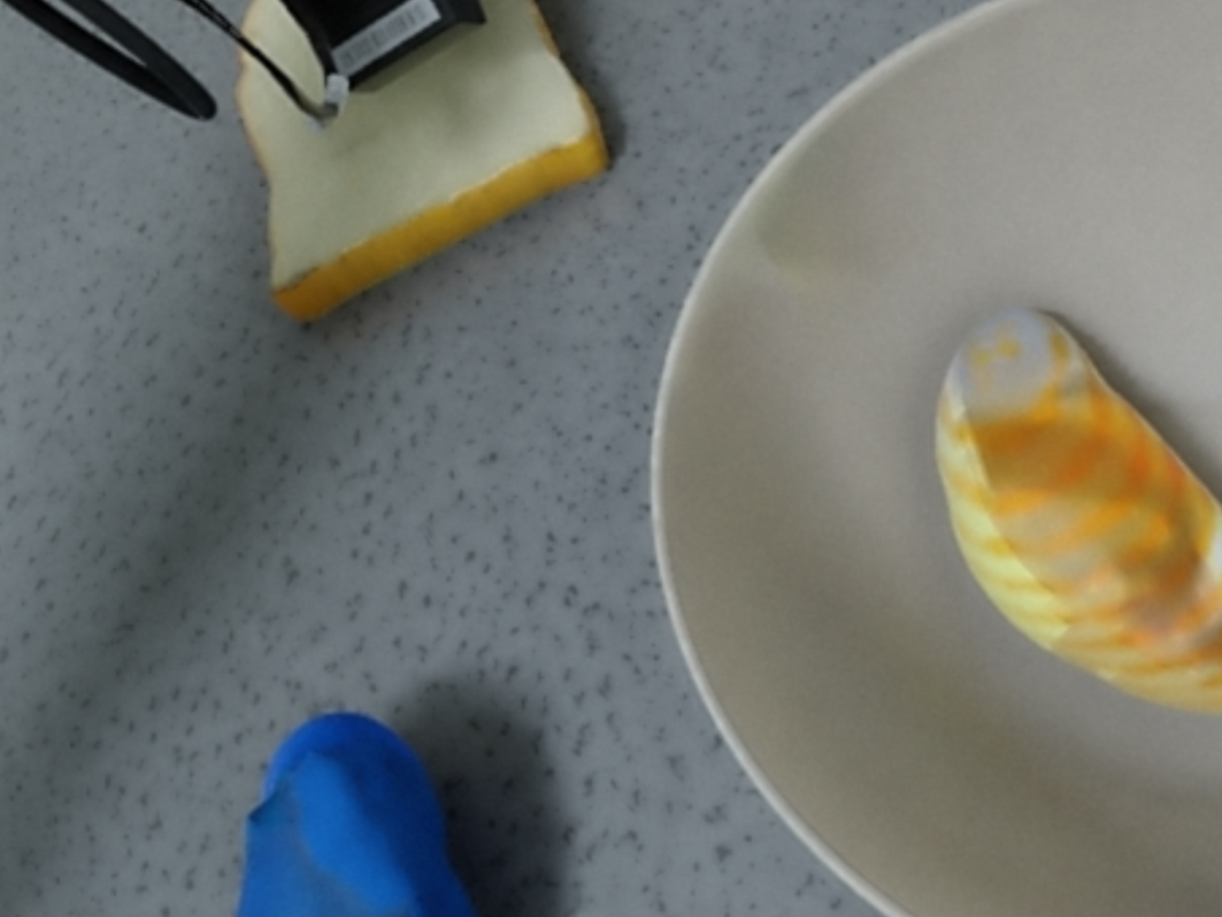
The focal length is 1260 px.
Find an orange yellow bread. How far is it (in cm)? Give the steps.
Pixel: (1017, 496)
Endpoints: (1014, 624), (1188, 468)
Apparent size = √((1188 - 1014)² + (624 - 468)²) = 234 px
True size ≈ 4.8 cm
Distance from the camera = focal length · true size / apparent size = 1260 · 4.8 / 234 = 25.8 cm
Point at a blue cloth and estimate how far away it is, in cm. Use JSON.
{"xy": [369, 877], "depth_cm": 25.4}
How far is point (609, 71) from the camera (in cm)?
39.1
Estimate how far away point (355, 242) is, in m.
0.368
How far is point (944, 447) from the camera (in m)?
0.274
